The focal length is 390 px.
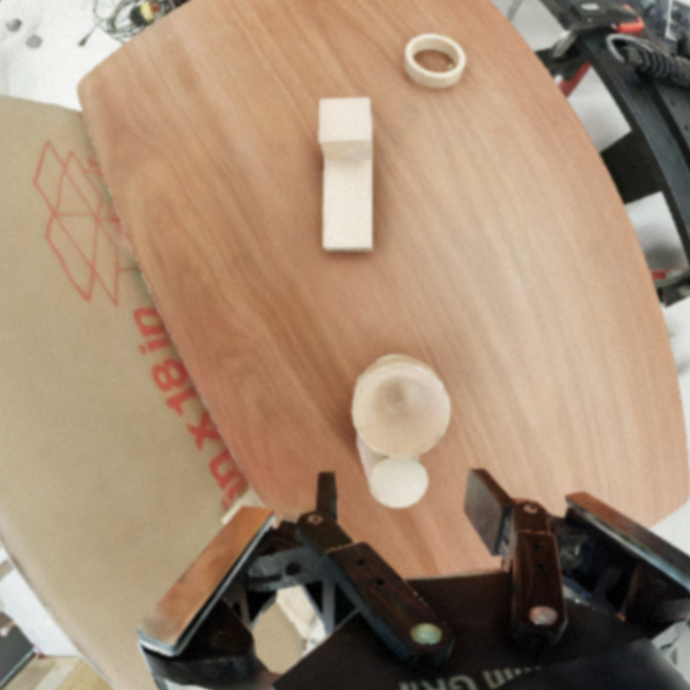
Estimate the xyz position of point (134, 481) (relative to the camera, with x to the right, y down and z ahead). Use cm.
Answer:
(-12.4, 7.7, 19.6)

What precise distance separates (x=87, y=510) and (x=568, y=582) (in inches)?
8.70

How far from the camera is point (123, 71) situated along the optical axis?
243 millimetres

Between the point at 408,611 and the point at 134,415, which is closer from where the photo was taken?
the point at 408,611

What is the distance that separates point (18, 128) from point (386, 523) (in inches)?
16.28

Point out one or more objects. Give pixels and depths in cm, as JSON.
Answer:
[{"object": "wooden goblet", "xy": [387, 389], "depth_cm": 20.5}]

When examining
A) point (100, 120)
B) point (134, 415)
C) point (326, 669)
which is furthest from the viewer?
point (100, 120)

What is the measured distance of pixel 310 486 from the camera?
10.36 inches

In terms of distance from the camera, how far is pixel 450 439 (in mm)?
252

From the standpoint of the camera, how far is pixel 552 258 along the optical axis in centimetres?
23.5

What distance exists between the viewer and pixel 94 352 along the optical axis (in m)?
0.209

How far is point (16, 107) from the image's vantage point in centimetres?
19.3

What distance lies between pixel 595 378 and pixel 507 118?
0.192 metres

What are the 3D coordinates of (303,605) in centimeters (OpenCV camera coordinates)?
(-3.3, 21.1, 26.8)

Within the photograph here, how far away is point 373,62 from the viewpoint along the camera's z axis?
0.756 ft

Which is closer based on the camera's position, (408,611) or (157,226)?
(408,611)

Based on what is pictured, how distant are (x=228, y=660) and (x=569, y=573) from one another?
114 mm

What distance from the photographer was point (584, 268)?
0.764 ft
